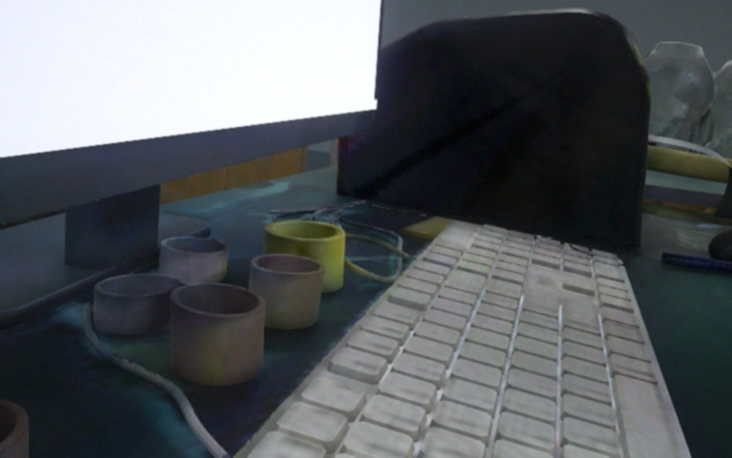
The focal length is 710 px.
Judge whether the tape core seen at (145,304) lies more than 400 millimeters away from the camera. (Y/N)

N

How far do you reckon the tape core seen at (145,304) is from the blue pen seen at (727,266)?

421 millimeters

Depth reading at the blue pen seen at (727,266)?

518 millimeters

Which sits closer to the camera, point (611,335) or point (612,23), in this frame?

point (611,335)

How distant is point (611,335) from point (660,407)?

71 millimeters

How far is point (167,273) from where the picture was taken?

361 millimeters

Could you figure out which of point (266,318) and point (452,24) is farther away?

point (452,24)

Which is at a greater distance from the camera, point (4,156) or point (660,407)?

point (660,407)

